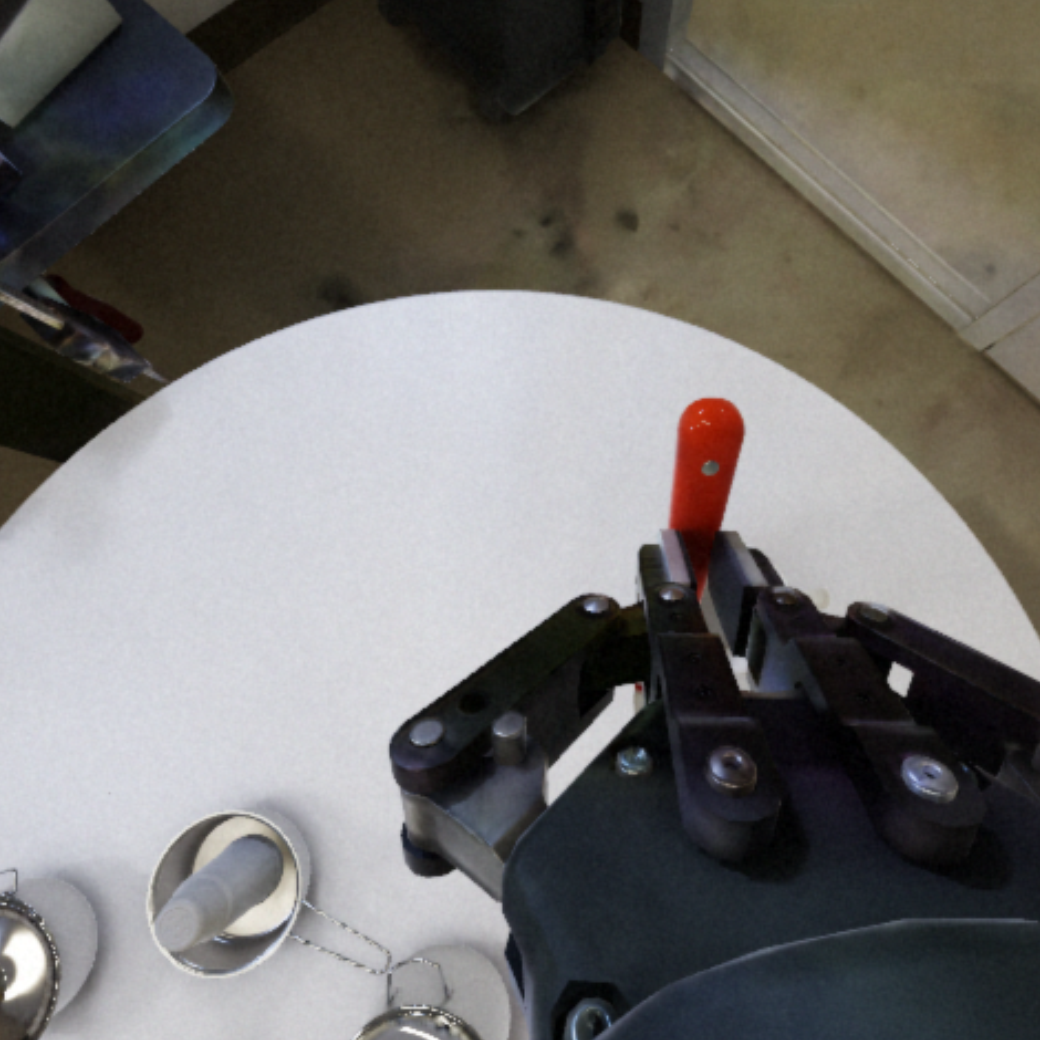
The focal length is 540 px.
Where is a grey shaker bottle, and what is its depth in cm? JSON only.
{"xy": [255, 870], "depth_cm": 35.2}
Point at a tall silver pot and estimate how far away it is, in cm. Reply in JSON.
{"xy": [454, 988], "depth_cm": 32.9}
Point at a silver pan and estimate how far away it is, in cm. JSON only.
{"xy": [253, 934], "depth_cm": 37.1}
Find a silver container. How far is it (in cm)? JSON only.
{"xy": [78, 948], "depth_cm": 35.2}
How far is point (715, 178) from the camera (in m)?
1.328
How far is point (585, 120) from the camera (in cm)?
134.9
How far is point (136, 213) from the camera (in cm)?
127.9
